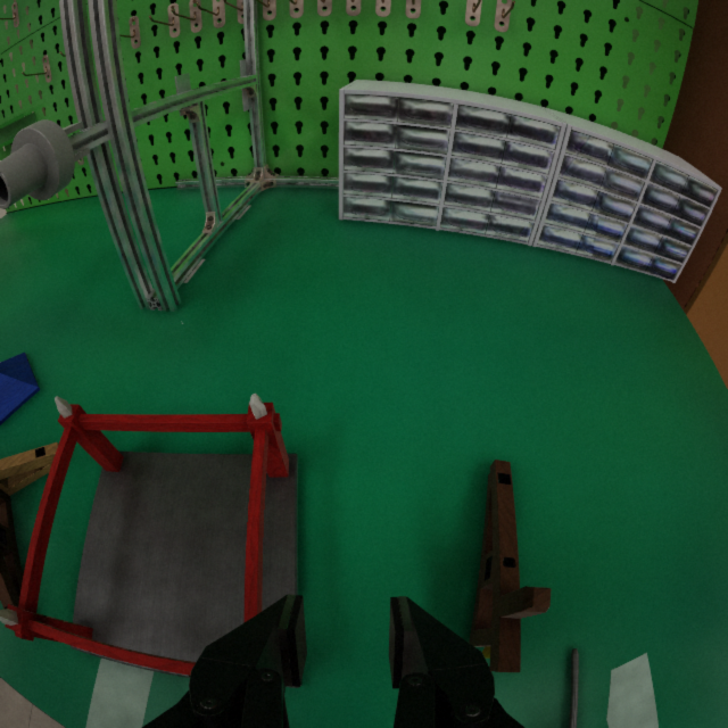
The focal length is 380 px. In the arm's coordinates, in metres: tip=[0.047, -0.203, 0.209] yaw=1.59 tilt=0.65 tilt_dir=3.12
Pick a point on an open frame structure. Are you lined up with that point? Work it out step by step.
Open frame structure: pixel (224, 531)
Going straight down, the gripper lands at: (348, 633)
Error right in the image ≈ -0.096 m
Error up in the image ≈ 0.069 m
Image right, in the arm's axes = (cos(yaw), sin(yaw)) = (cos(1.59), sin(1.59)) = (-0.019, 1.000)
Image up, in the arm's axes = (-sin(yaw), cos(yaw)) = (-1.000, -0.019)
Move = error right × image right + error up × image up = -0.096 × (-0.019, 1.000) + 0.069 × (-1.000, -0.019) = (-0.067, -0.097) m
Goal = tip + move = (0.047, -0.203) + (-0.067, -0.097) = (-0.020, -0.300) m
Distance to move = √((-0.067)² + (-0.097)²) = 0.118 m
Lined up (within 0.02 m)? 0.118 ≥ 0.02, so no
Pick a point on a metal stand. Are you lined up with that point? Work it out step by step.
Metal stand: pixel (34, 163)
Going straight down, the gripper lands at: (348, 633)
Error right in the image ≈ -0.249 m
Error up in the image ≈ 0.227 m
Image right, in the arm's axes = (cos(yaw), sin(yaw)) = (cos(1.59), sin(1.59)) = (-0.019, 1.000)
Image up, in the arm's axes = (-sin(yaw), cos(yaw)) = (-1.000, -0.019)
Move = error right × image right + error up × image up = -0.249 × (-0.019, 1.000) + 0.227 × (-1.000, -0.019) = (-0.222, -0.253) m
Goal = tip + move = (0.047, -0.203) + (-0.222, -0.253) = (-0.175, -0.456) m
Distance to move = √((-0.222)² + (-0.253)²) = 0.337 m
Lined up (within 0.02 m)? 0.337 ≥ 0.02, so no
